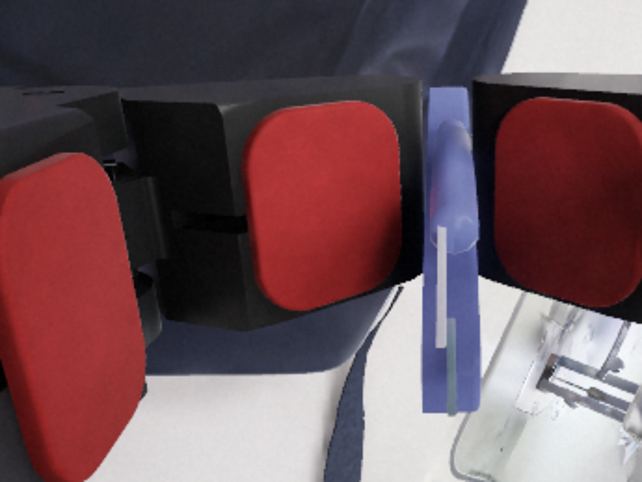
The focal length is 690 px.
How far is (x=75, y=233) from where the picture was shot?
8.1 centimetres

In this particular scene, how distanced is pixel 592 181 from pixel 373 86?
0.137 ft

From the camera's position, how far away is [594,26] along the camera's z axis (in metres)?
0.39

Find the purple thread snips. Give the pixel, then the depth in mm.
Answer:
[454, 235], 104 mm

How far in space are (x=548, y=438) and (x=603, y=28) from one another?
0.29 meters

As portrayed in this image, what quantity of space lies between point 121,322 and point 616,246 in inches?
2.93

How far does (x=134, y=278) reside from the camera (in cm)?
12.2

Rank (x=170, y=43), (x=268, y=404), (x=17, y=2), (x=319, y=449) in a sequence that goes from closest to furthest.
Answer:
(x=17, y=2)
(x=170, y=43)
(x=268, y=404)
(x=319, y=449)

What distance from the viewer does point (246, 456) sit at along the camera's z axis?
0.971 ft

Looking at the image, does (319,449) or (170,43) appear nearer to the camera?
(170,43)

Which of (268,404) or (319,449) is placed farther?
(319,449)

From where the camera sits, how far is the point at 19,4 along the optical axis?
0.653 ft

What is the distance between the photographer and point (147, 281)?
127 mm

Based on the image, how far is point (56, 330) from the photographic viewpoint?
7.6 cm

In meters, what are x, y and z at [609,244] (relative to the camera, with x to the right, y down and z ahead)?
(0.047, 0.001, 0.108)

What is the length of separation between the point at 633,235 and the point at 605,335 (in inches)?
17.64

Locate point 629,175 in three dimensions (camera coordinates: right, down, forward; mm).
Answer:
(48, -10, 102)

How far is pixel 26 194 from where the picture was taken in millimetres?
72
